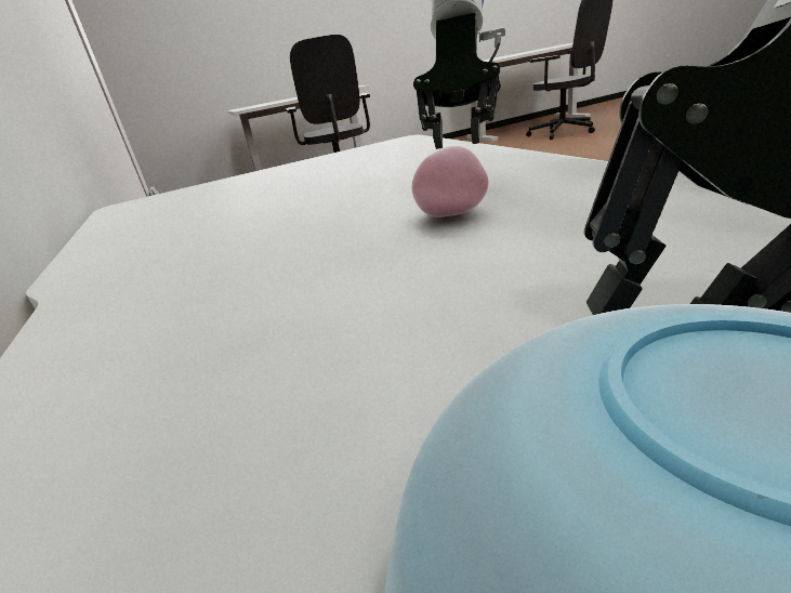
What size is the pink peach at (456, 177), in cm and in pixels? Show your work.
True span ≈ 6.4 cm
Endpoints: (414, 199), (482, 165)
Span in pixels = √((482 - 414)² + (199 - 165)²) = 76 px
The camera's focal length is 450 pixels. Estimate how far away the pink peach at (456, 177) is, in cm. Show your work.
Depth = focal length · true span / span in pixels = 450 · 6.4 / 76 = 37.9 cm
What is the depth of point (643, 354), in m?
0.09
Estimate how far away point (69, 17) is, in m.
1.10
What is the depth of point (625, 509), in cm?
6.3
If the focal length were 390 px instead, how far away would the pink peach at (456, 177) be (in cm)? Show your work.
Depth = focal length · true span / span in pixels = 390 · 6.4 / 76 = 32.8 cm
